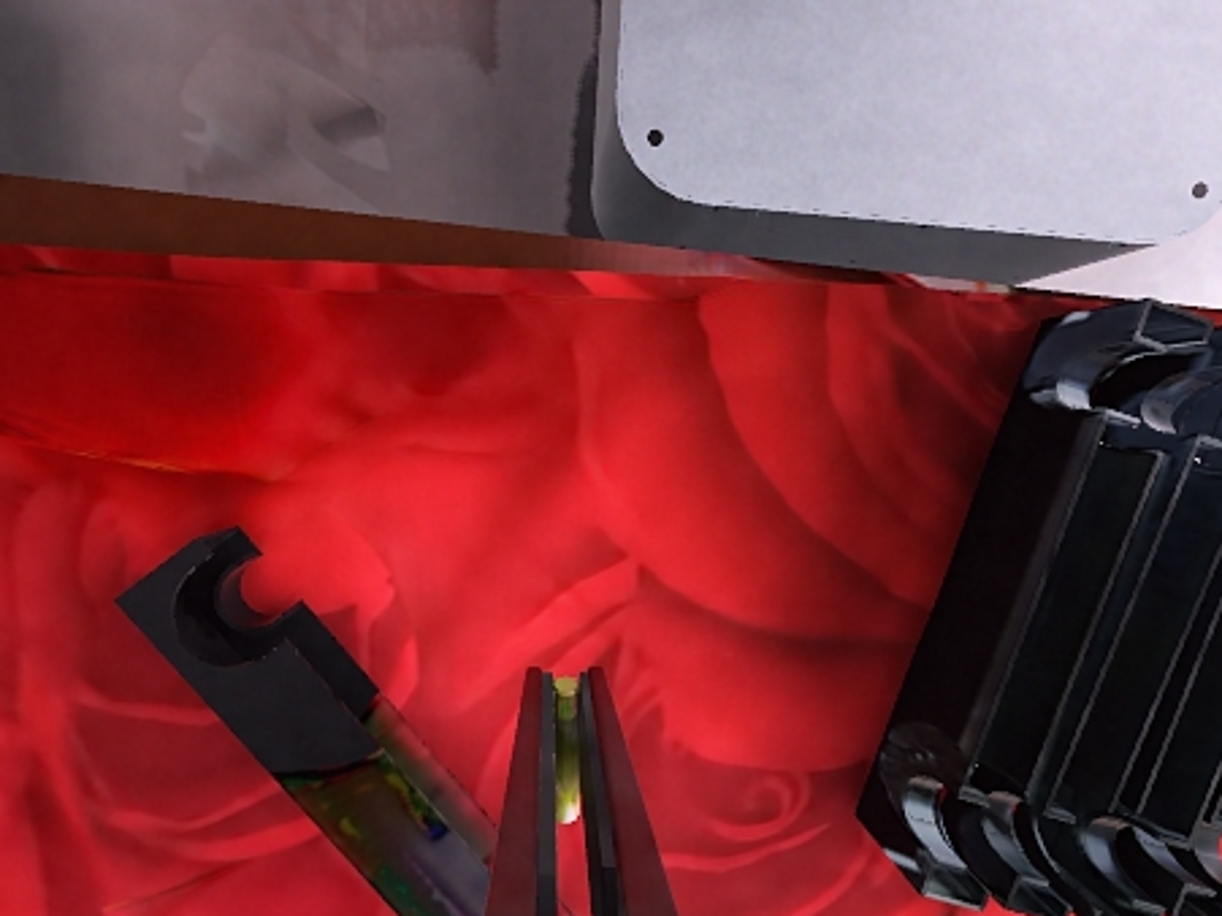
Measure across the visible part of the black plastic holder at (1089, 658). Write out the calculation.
Actual size ≈ 19.7 cm
Endpoints: (997, 904), (1215, 325)
Size in pixels = √((1215 − 997)² + (904 − 325)²) = 619 px
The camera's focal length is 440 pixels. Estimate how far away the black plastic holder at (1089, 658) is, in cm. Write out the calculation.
Distance from the camera = focal length × actual size ÷ size in pixels = 440 × 19.7 ÷ 619 = 14.0 cm
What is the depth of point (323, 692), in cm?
13.9
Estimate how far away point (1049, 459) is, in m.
0.143
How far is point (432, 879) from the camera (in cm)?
14.3
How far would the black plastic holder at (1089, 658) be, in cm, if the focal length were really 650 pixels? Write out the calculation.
Distance from the camera = focal length × actual size ÷ size in pixels = 650 × 19.7 ÷ 619 = 20.7 cm
